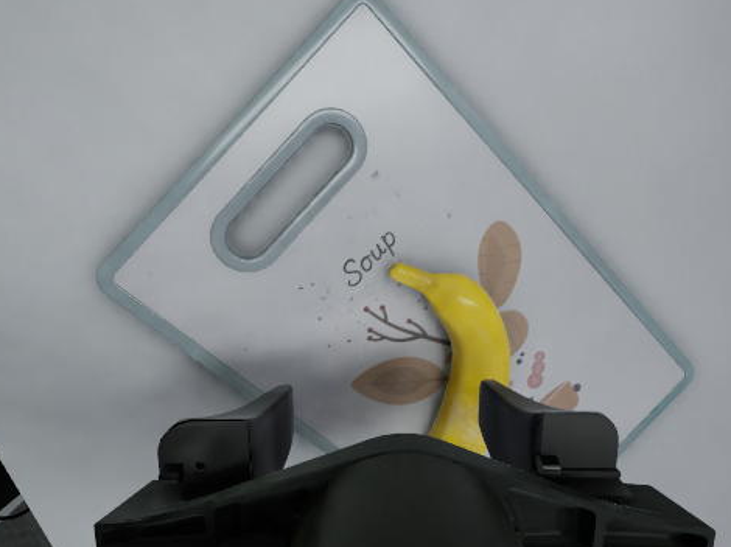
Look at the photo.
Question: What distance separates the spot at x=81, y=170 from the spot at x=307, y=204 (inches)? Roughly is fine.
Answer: 5 in.

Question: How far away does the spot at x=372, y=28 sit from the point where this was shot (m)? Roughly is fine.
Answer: 0.27 m.

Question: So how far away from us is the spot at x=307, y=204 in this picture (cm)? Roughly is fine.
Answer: 28 cm.

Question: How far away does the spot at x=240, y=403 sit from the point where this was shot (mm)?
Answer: 310 mm.

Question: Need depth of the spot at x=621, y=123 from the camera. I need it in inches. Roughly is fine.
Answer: 12 in.

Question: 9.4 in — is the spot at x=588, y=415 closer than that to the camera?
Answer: Yep.

